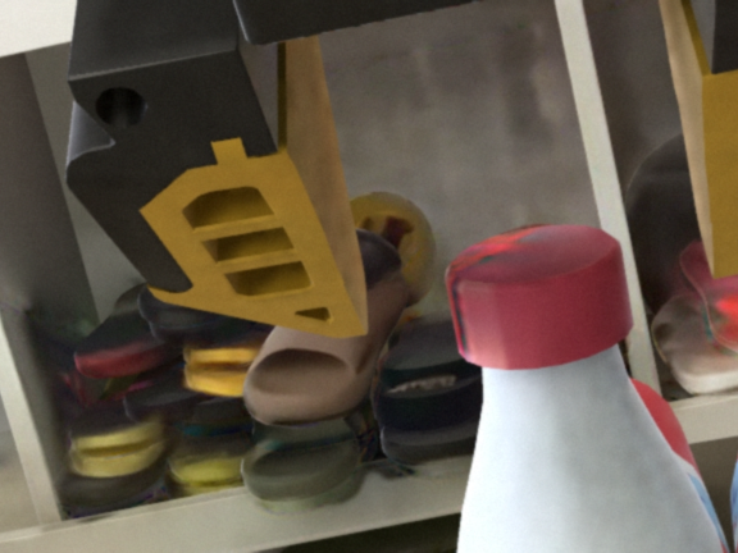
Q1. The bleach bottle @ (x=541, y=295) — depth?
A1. about 261 mm

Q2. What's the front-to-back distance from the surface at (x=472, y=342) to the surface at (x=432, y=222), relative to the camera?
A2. about 1586 mm

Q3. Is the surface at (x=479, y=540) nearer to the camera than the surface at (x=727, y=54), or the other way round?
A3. the surface at (x=727, y=54)

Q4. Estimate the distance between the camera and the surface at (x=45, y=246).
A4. about 1770 mm

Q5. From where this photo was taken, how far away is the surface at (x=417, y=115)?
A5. about 1823 mm

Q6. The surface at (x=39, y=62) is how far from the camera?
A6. about 1828 mm

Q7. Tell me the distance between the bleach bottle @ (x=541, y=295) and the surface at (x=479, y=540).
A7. about 42 mm

